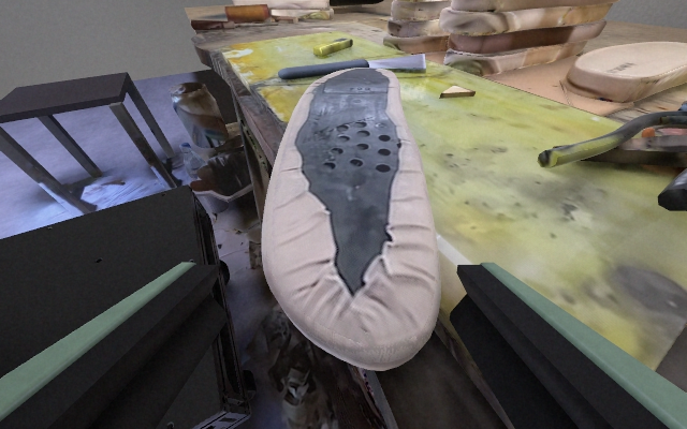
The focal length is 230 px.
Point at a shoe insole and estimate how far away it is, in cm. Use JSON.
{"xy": [321, 223], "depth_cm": 9.8}
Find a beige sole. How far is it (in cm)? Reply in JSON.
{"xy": [607, 79], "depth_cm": 24.5}
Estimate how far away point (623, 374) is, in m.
0.04
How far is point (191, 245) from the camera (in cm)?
48.5
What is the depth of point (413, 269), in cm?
8.3
